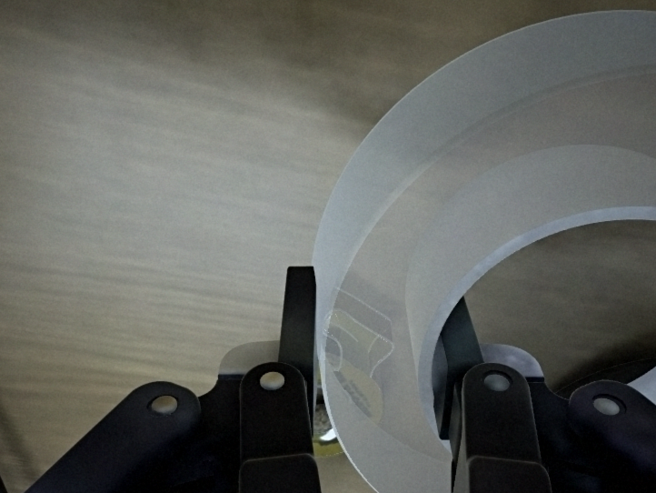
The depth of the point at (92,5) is 20.4 cm.
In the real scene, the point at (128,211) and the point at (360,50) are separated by 10.0 cm, point to point.
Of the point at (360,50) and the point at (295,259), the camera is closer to the point at (360,50).
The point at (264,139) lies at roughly 22.7 cm from the camera.
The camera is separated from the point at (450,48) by 21.1 cm.
